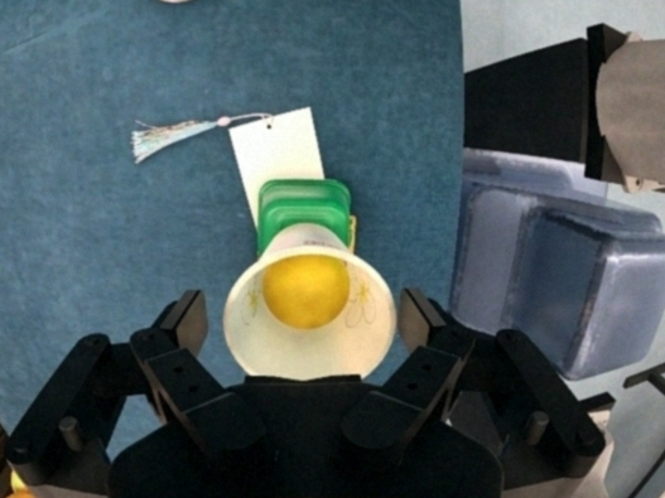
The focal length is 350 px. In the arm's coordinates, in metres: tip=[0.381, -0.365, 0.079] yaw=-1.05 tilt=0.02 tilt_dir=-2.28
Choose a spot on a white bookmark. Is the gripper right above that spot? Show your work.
White bookmark: at (285, 138)
Going straight down, the gripper lands at: (302, 286)
Error right in the picture ≈ -0.012 m
Error up in the picture ≈ 0.072 m
Picture right, in the arm's axes = (cos(yaw), sin(yaw)) = (cos(-1.05), sin(-1.05)) = (0.498, -0.867)
Picture up, in the arm's axes = (-sin(yaw), cos(yaw)) = (0.867, 0.498)
Move = error right × picture right + error up × picture up = -0.012 × (0.498, -0.867) + 0.072 × (0.867, 0.498) = (0.056, 0.046) m
New position = tip + move = (0.381, -0.365) + (0.056, 0.046) = (0.437, -0.319) m
Length of the move = √(0.056² + 0.046²) = 0.072 m
Lined up (within 0.02 m)? 0.072 ≥ 0.02, so no
